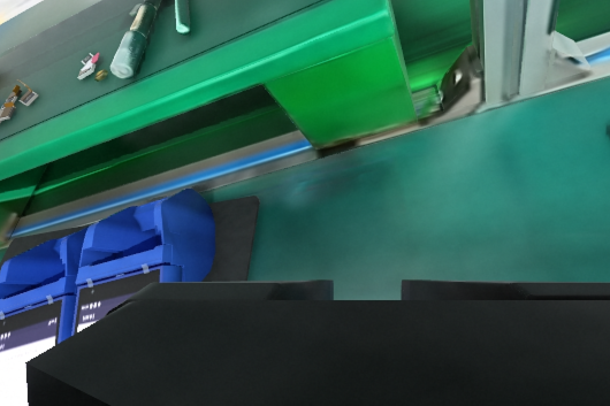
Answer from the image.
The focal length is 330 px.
* **fingertip-to-green stick lateral offset:** Left 13.3 cm
* **sideways and up-down fingertip shift to pixel (370, 124):** Right 1.0 cm, then up 7.2 cm
* **left-right and up-down from the gripper's centerline to pixel (299, 75):** Left 4.0 cm, then up 10.1 cm
* **lateral correction for pixel (83, 296):** Left
* **Image up/down needed from the gripper axis for the green stick:** Up
* **the green stick along-axis distance ahead of gripper:** 15.1 cm
